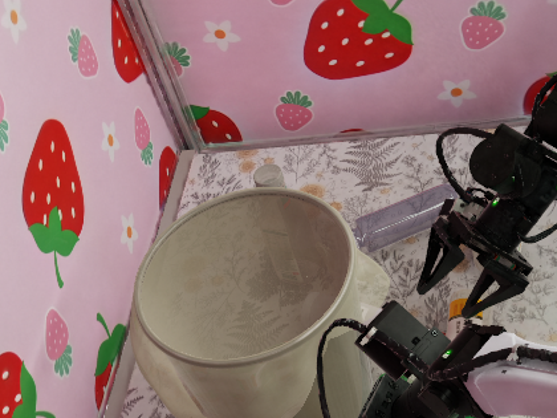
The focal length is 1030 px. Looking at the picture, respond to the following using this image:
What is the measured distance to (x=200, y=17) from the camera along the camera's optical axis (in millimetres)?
1672

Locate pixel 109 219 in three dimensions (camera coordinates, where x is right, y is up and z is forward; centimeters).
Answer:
(-25.7, -1.6, 157.2)

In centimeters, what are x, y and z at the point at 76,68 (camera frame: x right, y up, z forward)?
(-29.4, 20.4, 150.2)

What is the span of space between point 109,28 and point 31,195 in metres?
0.385

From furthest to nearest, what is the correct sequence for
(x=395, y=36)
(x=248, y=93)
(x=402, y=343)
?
(x=248, y=93) → (x=395, y=36) → (x=402, y=343)

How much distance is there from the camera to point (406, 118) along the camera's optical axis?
1.768 meters

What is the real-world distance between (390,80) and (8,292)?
2.444 feet

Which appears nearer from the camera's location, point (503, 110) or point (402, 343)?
point (402, 343)

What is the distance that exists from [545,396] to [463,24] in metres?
0.878

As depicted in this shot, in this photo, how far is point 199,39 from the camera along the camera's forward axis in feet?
5.592

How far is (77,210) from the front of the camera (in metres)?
1.475

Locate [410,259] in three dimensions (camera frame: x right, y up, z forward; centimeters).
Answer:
(19.4, -7.4, 152.2)

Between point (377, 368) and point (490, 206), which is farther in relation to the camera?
point (377, 368)

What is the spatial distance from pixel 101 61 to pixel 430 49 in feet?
1.704

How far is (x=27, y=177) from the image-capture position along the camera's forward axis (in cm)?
134.5

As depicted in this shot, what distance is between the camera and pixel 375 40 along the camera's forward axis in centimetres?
165.4

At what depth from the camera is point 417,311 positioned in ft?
4.768

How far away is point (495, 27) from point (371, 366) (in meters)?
0.575

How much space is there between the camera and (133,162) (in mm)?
1672

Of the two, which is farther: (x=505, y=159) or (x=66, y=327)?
(x=66, y=327)

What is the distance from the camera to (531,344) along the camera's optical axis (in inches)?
35.53

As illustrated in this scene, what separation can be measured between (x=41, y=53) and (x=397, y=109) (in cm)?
63.2

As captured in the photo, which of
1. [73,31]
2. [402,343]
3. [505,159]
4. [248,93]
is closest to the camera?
[402,343]
